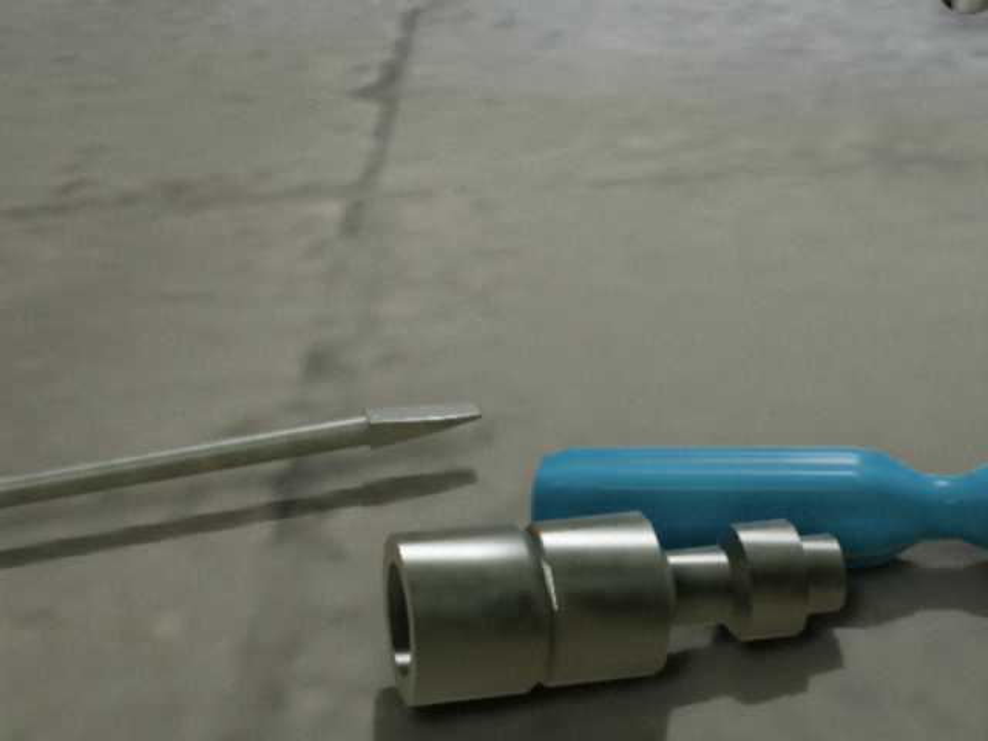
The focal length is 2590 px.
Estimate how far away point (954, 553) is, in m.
0.420
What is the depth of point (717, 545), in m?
0.398
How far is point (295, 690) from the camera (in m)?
0.400
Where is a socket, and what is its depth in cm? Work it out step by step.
Position in the image: (587, 624)
Endpoints: (386, 621), (845, 573)
Apparent size = √((845 − 386)² + (621 − 573)²) = 462 px
Real size ≈ 7.0 cm
Depth = focal length × real size / apparent size = 2590 × 7.0 / 462 = 39.2 cm
